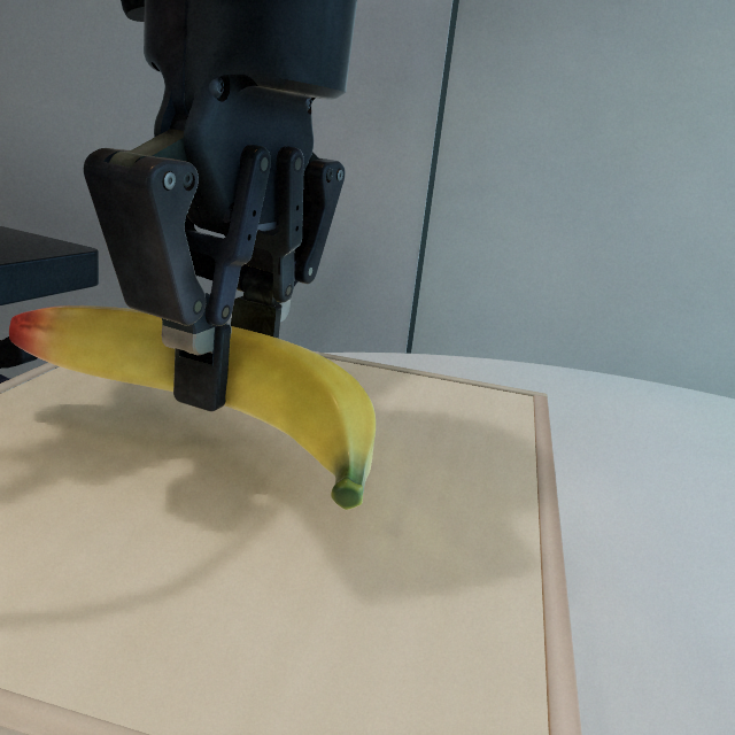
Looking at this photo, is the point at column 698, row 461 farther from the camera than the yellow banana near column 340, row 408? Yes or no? Yes
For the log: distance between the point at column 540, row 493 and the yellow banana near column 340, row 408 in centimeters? Around 10.6 centimetres
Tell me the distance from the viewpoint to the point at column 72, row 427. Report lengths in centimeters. Around 29.4 centimetres
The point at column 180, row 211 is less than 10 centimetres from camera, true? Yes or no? No
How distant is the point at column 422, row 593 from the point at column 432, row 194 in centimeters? Around 107.0 centimetres
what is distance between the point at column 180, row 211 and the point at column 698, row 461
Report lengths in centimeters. Around 41.2 centimetres
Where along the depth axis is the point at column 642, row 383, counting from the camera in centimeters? Around 61.6 centimetres
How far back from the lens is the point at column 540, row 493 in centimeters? Around 28.4 centimetres
